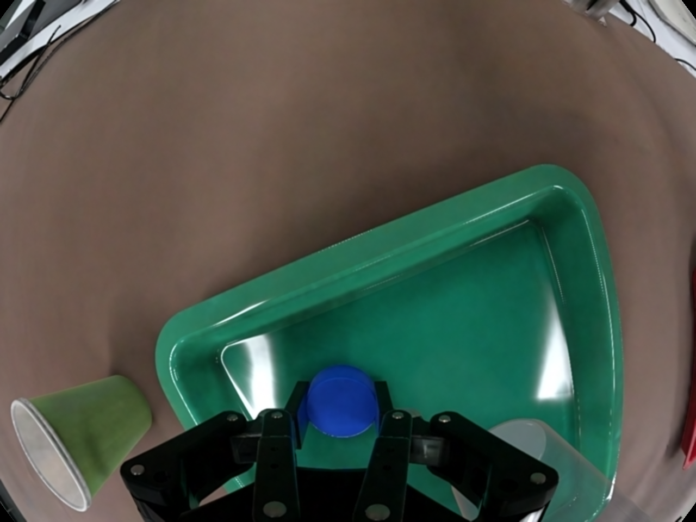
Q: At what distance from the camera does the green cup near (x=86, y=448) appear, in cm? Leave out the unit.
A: 8.8
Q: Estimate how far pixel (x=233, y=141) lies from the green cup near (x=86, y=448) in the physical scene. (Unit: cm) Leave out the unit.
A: 19.9
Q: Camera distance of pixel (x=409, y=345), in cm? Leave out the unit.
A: 15.3
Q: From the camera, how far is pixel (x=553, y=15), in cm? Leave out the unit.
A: 14.9
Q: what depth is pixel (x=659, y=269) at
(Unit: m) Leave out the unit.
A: 0.150
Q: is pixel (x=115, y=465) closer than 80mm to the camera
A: no
